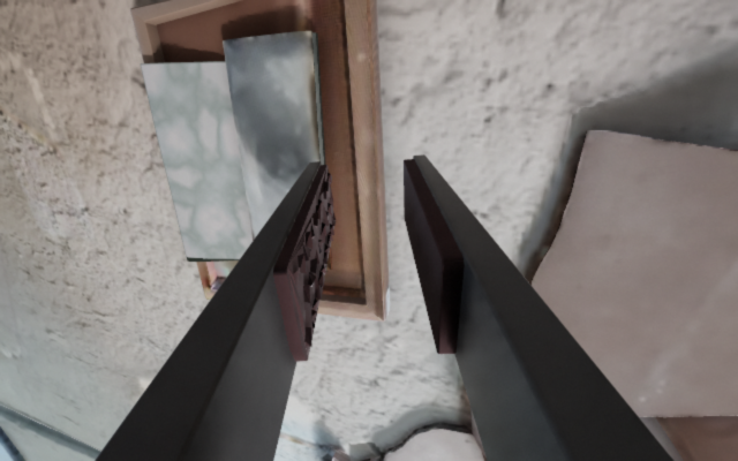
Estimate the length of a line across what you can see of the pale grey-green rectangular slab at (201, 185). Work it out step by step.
Real size ≈ 11.7 cm
Opposite edges: (182, 62), (213, 261)
Size in the image = sqrt((213 - 182)^2 + (261 - 62)^2) = 201 px
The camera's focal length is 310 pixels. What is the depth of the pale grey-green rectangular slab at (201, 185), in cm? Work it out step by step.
Depth = focal length * real size / size in the image = 310 * 11.7 / 201 = 18.0 cm
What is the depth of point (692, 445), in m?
0.141
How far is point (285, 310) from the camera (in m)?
0.048
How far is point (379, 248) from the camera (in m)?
0.175
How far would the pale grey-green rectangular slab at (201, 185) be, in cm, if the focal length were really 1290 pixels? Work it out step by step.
Depth = focal length * real size / size in the image = 1290 * 11.7 / 201 = 75.1 cm
